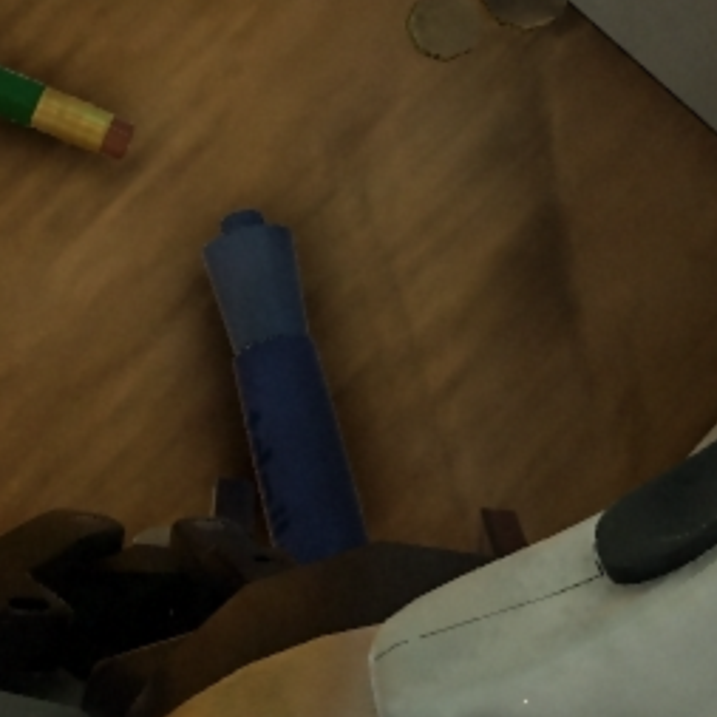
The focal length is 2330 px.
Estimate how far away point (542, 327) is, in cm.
48.9
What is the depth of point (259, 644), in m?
0.27
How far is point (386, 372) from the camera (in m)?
0.47
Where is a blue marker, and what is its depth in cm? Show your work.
Location: (290, 437)
Endpoints: (252, 460), (342, 438)
Size in the image = √((342 - 252)² + (460 - 438)²) = 93 px
Physical size ≈ 1.8 cm
Distance = focal length · physical size / size in the image = 2330 · 1.8 / 93 = 45.1 cm
